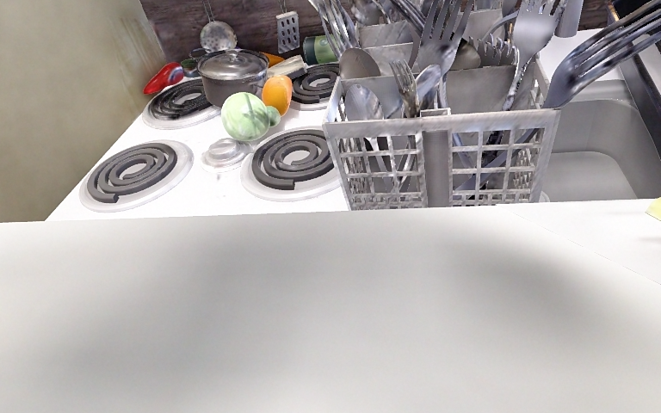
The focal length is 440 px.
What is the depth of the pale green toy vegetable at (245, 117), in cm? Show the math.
True size ~ 5.6 cm
Edges: (223, 104), (267, 131)
Size in pixels = sqrt((267 - 223)**2 + (131 - 104)**2) = 52 px
Depth = focal length * true size / size in pixels = 440 * 5.6 / 52 = 47.4 cm
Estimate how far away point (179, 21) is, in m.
0.64
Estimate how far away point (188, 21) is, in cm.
63.5
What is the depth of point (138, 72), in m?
0.62
